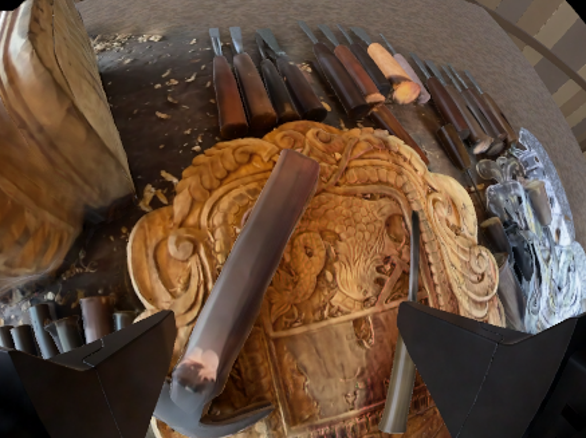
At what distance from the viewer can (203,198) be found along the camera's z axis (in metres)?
0.257

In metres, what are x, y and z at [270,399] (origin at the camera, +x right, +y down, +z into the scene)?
(-0.015, 0.145, 0.210)

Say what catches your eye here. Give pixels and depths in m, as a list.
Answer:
- brown handled hammer (235, 287): 0.212 m
- olive-brown handled chisel (396, 415): 0.201 m
- crumpled silvery sheets (538, 312): 0.326 m

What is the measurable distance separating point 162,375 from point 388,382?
218 millimetres

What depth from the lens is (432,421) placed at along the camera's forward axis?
8.91 inches

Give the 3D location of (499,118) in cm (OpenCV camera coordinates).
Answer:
(38.7, -19.3, 45.0)

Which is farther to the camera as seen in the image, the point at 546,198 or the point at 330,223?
the point at 546,198

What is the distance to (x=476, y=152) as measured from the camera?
0.424m

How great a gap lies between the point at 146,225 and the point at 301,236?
13.7 cm

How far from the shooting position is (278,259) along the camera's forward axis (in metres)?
0.231

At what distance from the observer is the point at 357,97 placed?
15.03 inches

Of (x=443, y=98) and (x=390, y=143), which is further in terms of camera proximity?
(x=443, y=98)

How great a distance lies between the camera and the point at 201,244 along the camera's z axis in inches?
9.54

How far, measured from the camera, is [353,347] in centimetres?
23.3

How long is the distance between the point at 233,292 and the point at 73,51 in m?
0.249

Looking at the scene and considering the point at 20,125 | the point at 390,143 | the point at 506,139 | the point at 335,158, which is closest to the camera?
the point at 20,125

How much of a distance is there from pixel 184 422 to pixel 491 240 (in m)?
0.427

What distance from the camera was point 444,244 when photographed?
285 millimetres
